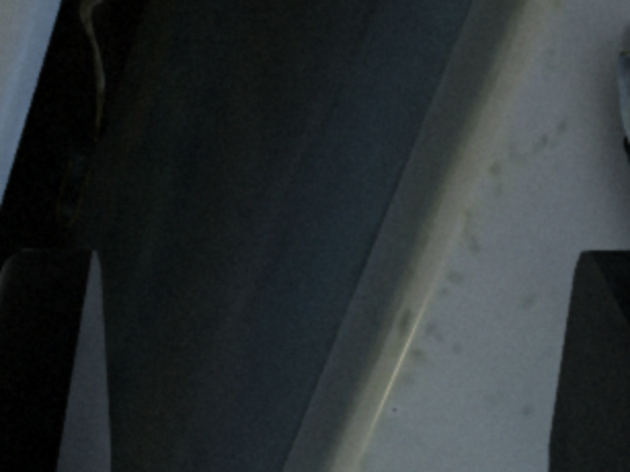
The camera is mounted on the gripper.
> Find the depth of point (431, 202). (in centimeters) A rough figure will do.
32 centimeters
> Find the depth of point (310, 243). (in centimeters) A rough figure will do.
42 centimeters
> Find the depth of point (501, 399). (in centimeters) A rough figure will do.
33 centimeters
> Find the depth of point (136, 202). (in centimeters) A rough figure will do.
88 centimeters
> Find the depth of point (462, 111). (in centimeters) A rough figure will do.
31 centimeters
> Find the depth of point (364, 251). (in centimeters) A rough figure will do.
36 centimeters
